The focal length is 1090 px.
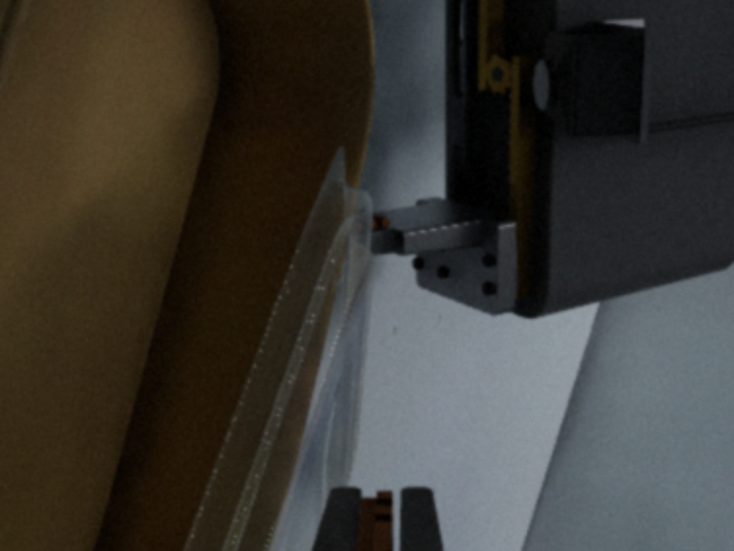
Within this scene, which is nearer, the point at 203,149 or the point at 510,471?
the point at 203,149

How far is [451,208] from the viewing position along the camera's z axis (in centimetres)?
30.6

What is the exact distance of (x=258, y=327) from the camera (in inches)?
9.73

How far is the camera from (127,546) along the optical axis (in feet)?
0.765

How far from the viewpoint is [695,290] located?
0.904 m

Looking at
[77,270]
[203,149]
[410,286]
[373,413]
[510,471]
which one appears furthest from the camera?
[510,471]

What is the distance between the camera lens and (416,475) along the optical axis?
45.9 centimetres

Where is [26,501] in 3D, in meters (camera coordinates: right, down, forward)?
(-0.065, 0.043, 0.210)

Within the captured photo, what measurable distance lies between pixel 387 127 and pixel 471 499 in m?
0.234

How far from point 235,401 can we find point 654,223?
14.3 cm

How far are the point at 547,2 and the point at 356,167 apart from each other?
0.070 meters

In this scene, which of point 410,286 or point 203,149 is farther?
point 410,286

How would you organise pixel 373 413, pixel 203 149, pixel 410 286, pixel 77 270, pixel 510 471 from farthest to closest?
pixel 510 471 → pixel 410 286 → pixel 373 413 → pixel 203 149 → pixel 77 270

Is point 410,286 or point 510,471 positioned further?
point 510,471

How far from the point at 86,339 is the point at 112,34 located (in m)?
0.062

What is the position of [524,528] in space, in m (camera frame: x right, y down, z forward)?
(0.099, 0.160, 0.682)

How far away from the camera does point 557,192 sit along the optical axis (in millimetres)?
292

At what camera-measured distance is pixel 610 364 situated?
2.732 feet

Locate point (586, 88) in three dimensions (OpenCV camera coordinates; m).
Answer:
(0.052, -0.044, 0.254)

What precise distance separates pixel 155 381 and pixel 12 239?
0.057 metres

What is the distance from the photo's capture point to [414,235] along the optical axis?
28.2cm

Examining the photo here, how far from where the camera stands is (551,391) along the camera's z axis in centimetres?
73.2

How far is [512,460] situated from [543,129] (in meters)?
0.377
